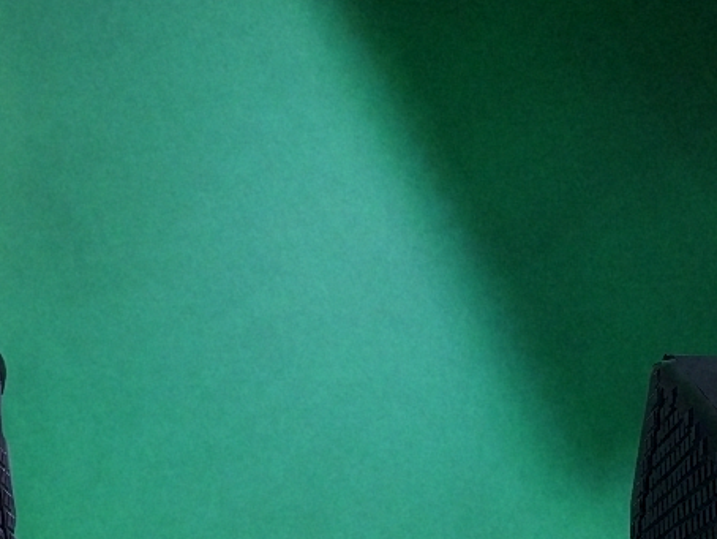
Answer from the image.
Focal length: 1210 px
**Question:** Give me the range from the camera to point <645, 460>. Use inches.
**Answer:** 4.3 in

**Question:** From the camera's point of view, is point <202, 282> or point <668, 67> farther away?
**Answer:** Point <668, 67>

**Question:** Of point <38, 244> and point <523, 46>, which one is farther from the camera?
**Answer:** Point <523, 46>

